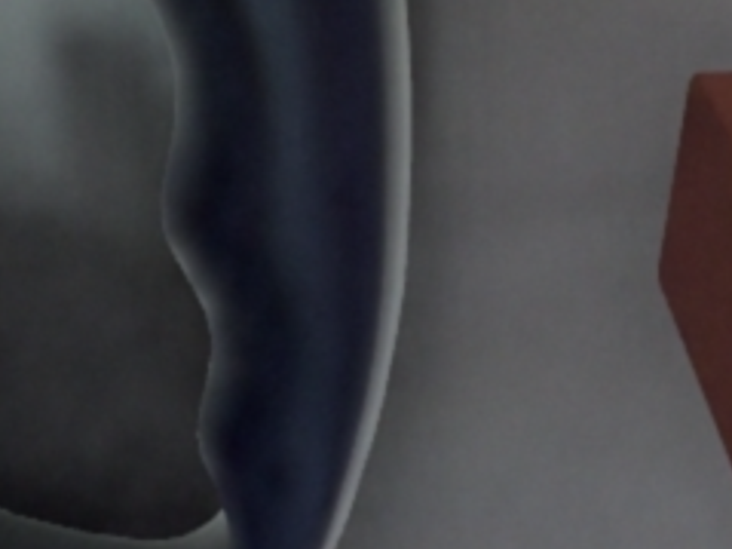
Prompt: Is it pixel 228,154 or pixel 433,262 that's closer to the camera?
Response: Pixel 228,154

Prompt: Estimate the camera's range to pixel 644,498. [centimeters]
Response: 12.0 cm

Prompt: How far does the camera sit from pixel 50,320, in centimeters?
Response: 11.1 cm

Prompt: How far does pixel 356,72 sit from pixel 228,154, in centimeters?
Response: 1.0 cm

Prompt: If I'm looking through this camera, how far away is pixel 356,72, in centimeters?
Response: 7.9 cm

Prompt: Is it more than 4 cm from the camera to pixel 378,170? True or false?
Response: True

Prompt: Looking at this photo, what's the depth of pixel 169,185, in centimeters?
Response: 8.5 cm

